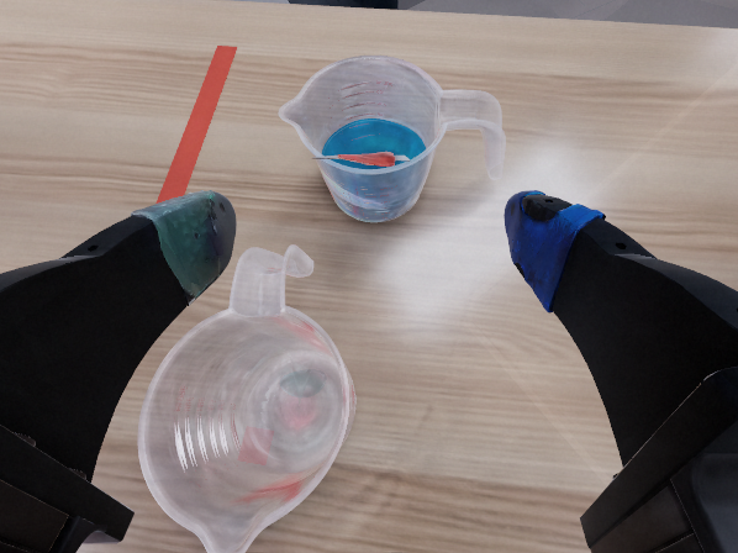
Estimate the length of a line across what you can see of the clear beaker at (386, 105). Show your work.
Actual size ≈ 9.8 cm
Edges: (368, 55), (420, 193)
Size in pixels = √((420 − 368)² + (193 − 55)²) = 147 px
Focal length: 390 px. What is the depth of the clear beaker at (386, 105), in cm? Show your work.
Distance from the camera = focal length × actual size ÷ size in pixels = 390 × 9.8 ÷ 147 = 26.0 cm
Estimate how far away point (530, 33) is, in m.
0.378
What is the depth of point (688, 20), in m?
1.397
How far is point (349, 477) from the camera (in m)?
0.237
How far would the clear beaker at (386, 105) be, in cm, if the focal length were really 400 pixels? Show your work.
Distance from the camera = focal length × actual size ÷ size in pixels = 400 × 9.8 ÷ 147 = 26.7 cm
